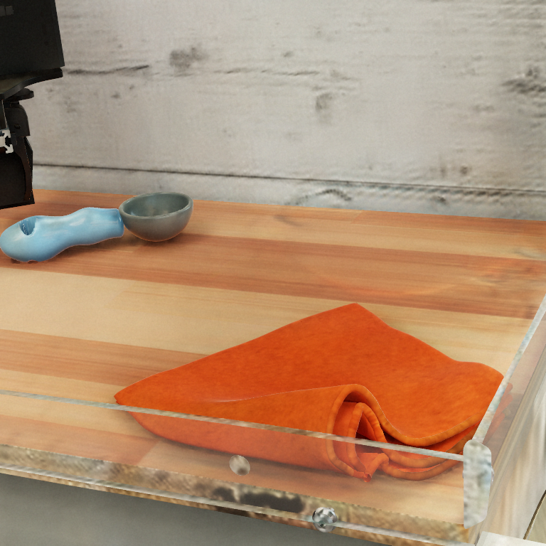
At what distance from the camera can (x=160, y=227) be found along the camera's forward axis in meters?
0.52

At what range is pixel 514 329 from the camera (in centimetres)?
41.8

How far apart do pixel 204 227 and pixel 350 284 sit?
108 mm

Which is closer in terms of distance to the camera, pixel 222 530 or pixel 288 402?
pixel 288 402

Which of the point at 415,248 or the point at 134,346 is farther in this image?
the point at 415,248

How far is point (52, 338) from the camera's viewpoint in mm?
441

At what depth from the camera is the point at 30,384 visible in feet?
1.33

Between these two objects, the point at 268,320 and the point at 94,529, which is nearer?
the point at 94,529

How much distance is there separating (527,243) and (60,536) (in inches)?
9.43

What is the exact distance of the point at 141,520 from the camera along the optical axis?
37.5 centimetres

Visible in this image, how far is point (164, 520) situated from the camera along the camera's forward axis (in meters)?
0.37

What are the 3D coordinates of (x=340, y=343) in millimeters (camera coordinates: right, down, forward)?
(24, 25, 395)

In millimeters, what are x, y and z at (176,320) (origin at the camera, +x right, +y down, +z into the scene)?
(-38, 19, 449)

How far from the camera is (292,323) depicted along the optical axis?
0.42 meters

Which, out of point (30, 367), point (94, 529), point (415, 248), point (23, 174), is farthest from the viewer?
point (23, 174)

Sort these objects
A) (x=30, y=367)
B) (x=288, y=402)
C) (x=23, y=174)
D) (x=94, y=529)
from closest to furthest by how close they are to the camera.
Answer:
1. (x=288, y=402)
2. (x=94, y=529)
3. (x=30, y=367)
4. (x=23, y=174)

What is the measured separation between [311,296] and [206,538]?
128 mm

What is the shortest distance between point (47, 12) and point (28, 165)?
74 millimetres

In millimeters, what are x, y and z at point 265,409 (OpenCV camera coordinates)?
(-2, 41, 340)

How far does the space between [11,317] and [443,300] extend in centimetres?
17.7

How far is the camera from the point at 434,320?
0.43m

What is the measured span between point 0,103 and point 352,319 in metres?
0.20

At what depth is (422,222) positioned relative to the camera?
1.755ft
